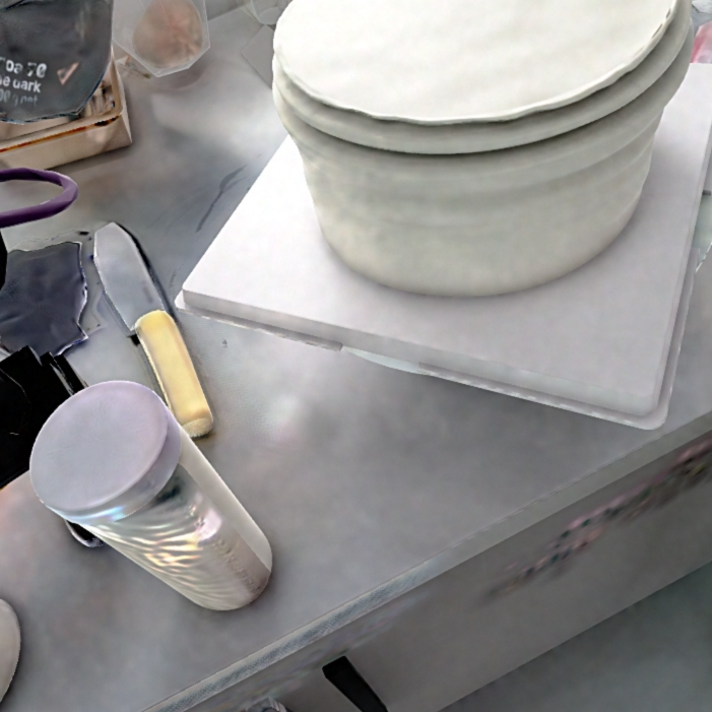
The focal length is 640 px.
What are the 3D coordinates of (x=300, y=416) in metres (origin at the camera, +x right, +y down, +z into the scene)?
(-0.043, 0.046, 0.483)

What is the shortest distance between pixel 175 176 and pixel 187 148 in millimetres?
47

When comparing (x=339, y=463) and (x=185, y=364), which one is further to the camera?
(x=185, y=364)

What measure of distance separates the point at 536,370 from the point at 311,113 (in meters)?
0.171

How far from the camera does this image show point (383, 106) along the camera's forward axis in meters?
0.297

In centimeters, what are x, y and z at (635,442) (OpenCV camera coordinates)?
(18.2, 5.7, 43.1)

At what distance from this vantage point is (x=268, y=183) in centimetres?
46.2

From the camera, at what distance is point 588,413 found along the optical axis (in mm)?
329

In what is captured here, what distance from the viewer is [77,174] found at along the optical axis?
725mm

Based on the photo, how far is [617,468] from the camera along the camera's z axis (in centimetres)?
43.7

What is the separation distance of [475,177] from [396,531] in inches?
9.20

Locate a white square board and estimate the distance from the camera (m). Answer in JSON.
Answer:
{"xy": [579, 358], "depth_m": 0.335}

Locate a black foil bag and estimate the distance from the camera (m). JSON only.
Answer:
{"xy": [17, 41], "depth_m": 0.620}

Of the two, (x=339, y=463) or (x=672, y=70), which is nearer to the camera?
(x=672, y=70)

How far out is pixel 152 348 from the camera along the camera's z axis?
525mm

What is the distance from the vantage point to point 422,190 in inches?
12.09

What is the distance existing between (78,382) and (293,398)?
15.6 centimetres

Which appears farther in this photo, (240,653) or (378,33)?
(240,653)

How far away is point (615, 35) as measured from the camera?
0.983 feet

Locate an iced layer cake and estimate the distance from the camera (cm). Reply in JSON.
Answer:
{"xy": [386, 56], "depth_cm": 31.9}
